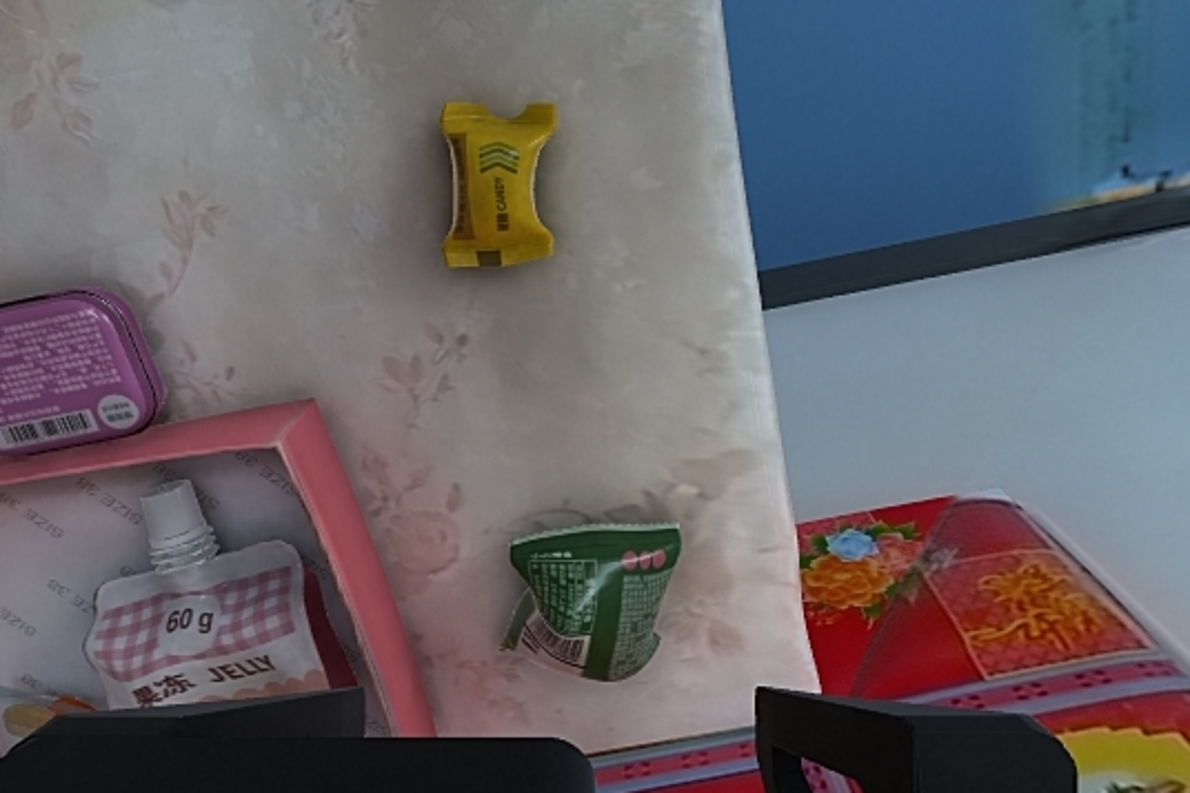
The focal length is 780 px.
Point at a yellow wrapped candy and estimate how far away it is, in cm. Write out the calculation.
Location: (516, 234)
Endpoints: (498, 118), (498, 265)
Apparent size = 265 − 118 = 147 px
Physical size ≈ 4.3 cm
Distance from the camera = focal length × physical size / apparent size = 780 × 4.3 / 147 = 22.8 cm
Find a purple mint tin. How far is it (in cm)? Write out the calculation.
Location: (72, 378)
Endpoints: (32, 295), (62, 448)
Apparent size = √((62 − 32)² + (448 − 295)²) = 156 px
Physical size ≈ 4.8 cm
Distance from the camera = focal length × physical size / apparent size = 780 × 4.8 / 156 = 24.0 cm
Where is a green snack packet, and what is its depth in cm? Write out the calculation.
Location: (611, 623)
Endpoints: (581, 677), (597, 524)
Apparent size = √((597 − 581)² + (677 − 524)²) = 154 px
Physical size ≈ 5.2 cm
Distance from the camera = focal length × physical size / apparent size = 780 × 5.2 / 154 = 26.3 cm
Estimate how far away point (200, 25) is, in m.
0.22
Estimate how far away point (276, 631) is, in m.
0.25
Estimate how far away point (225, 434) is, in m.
0.23
